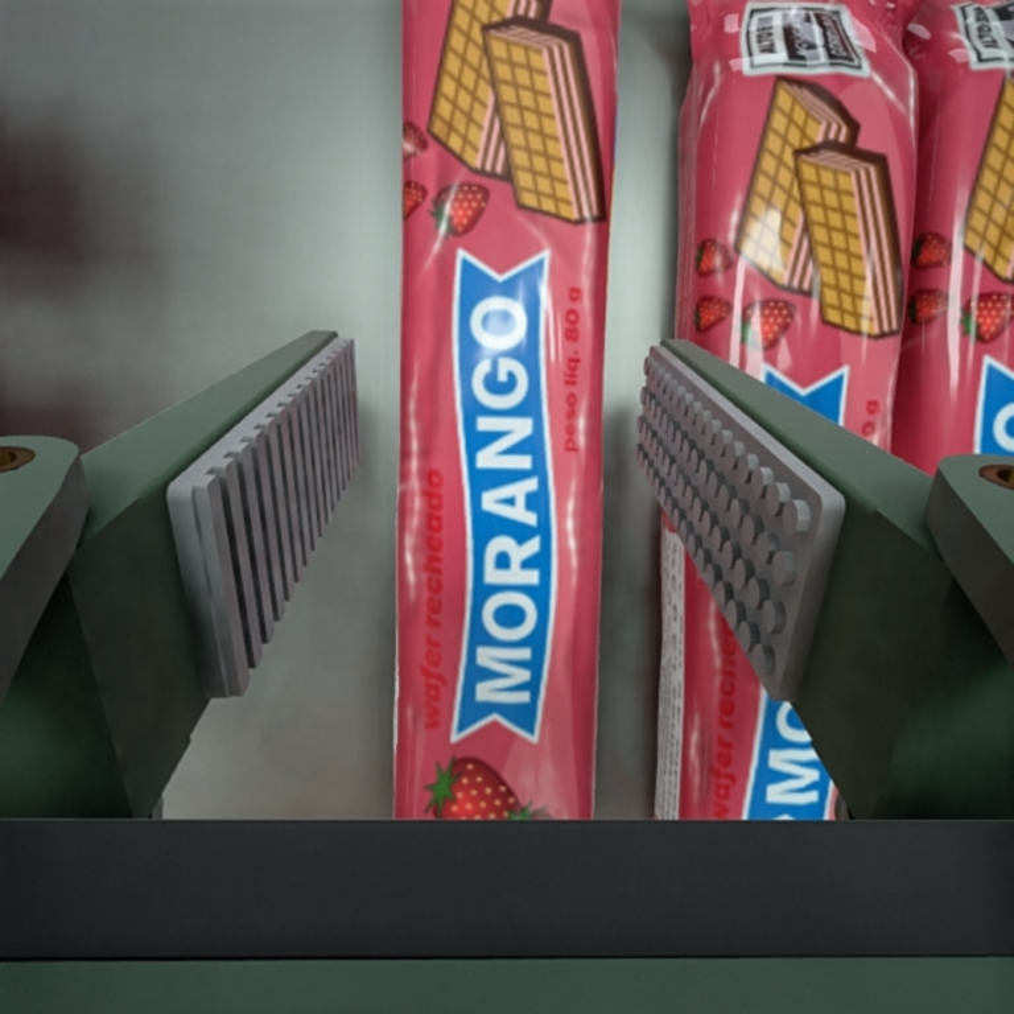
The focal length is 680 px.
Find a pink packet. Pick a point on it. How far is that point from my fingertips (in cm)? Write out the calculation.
Where the fingertips would meet: pixel (498, 401), depth ≈ 12.2 cm
Pink packet: pixel (498, 83), depth ≈ 12.2 cm
Ahead = object depth - fingertip depth = 12.2 - 12.2 = 0.0 cm
Right of the fingertips ≈ 0.0 cm
Down from the fingertips ≈ -5.7 cm
Straight-line distance = √(ahead² + right² + down²) = √(0.0² + 0.0² + (-5.7)²) = 5.7 cm
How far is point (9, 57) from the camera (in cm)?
14.5
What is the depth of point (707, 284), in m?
0.129
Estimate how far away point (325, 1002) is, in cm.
1.9
